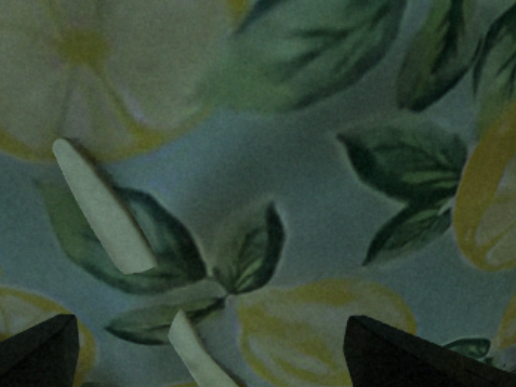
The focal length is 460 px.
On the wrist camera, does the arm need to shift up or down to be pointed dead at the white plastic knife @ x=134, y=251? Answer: Up.
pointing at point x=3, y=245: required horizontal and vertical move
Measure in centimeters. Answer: 6.3 cm left / 1.4 cm up.
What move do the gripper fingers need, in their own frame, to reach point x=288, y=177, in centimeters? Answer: 2.1 cm right / 3.6 cm up / 2.3 cm forward.
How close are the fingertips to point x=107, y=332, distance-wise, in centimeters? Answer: About 5.9 cm.
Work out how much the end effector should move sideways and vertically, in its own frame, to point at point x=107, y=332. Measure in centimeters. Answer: 3.4 cm left / 2.2 cm down.
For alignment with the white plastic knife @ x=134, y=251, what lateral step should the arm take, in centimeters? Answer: 2.2 cm left.
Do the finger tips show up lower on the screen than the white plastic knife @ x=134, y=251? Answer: Yes.
